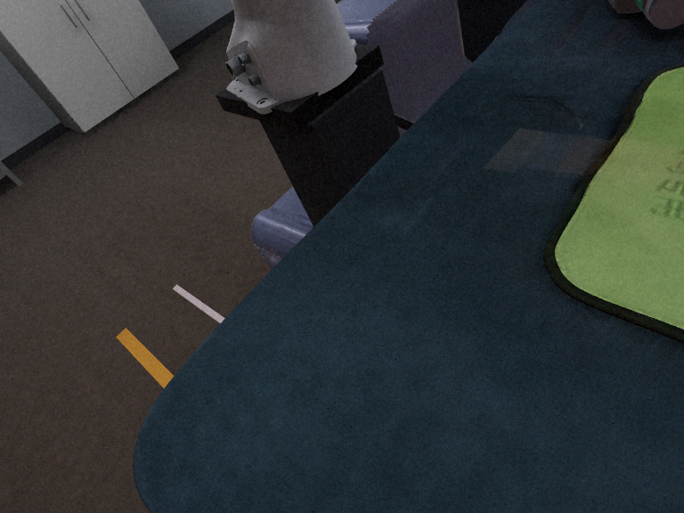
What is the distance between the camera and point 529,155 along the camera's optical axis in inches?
15.27

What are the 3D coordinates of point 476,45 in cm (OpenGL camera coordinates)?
(27.8, 43.4, -90.6)

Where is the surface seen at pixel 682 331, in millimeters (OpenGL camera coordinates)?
(187, -41, -241)

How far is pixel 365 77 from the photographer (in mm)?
613

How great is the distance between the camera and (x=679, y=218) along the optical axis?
292mm

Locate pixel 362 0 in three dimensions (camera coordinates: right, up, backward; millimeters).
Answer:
(35, 442, -759)

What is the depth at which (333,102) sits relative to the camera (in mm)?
592

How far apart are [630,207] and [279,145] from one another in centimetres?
49.9

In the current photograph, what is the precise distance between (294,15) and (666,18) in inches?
15.20

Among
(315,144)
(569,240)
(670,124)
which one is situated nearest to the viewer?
(569,240)

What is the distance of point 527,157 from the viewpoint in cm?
38.7

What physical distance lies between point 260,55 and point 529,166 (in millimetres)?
356

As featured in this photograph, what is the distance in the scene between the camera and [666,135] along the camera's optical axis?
0.346 m

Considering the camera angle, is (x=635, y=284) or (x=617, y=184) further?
(x=617, y=184)

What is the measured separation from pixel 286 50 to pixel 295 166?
7.45 inches

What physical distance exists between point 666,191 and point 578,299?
114mm

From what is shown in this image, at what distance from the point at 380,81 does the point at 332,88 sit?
3.47 inches

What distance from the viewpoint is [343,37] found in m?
0.579

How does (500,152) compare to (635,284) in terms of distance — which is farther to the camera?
(500,152)

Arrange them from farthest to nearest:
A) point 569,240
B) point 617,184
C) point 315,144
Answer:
point 315,144 → point 617,184 → point 569,240

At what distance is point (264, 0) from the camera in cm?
50.7

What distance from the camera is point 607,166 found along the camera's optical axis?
34.3 cm

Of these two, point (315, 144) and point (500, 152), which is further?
point (315, 144)
